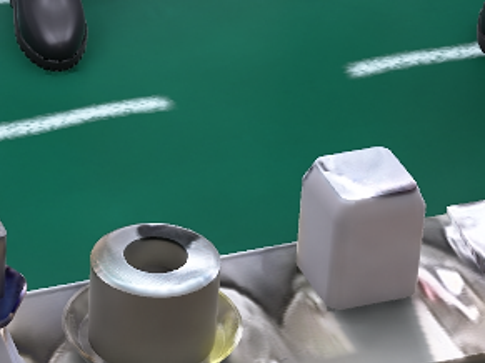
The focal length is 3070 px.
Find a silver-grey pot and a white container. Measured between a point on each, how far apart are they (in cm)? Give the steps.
Silver-grey pot: at (137, 297), depth ≈ 315.1 cm
White container: at (375, 260), depth ≈ 328.7 cm
Difference across the image ≈ 26.2 cm
Depth difference = 328.7 − 315.1 = 13.6 cm
Straight-line distance = √(difference across the image² + depth difference²) = √(26.2² + 13.6²) = 29.5 cm
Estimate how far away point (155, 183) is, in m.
3.553
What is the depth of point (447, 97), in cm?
372.6
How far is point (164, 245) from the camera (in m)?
3.232
